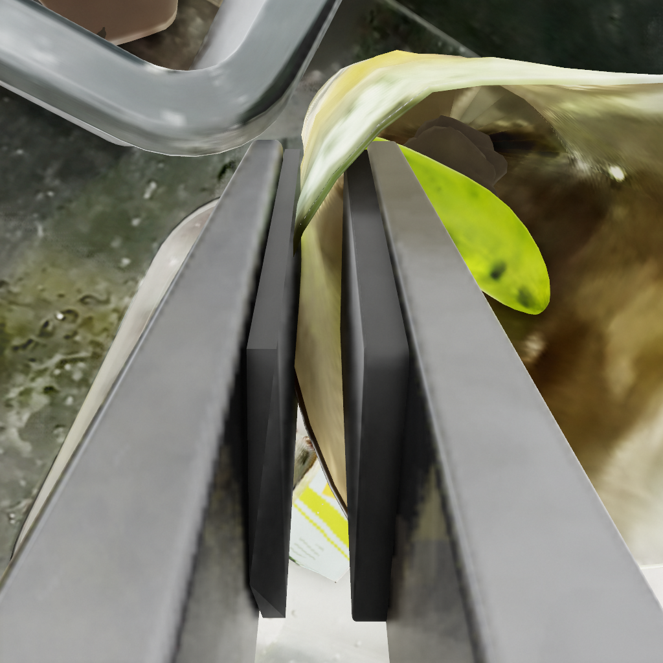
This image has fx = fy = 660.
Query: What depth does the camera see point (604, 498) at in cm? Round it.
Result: 10 centimetres
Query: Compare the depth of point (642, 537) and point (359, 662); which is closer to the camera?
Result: point (642, 537)
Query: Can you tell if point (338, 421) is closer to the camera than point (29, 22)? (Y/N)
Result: Y
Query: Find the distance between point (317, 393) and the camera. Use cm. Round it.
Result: 8 centimetres
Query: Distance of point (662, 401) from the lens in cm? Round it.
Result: 11 centimetres
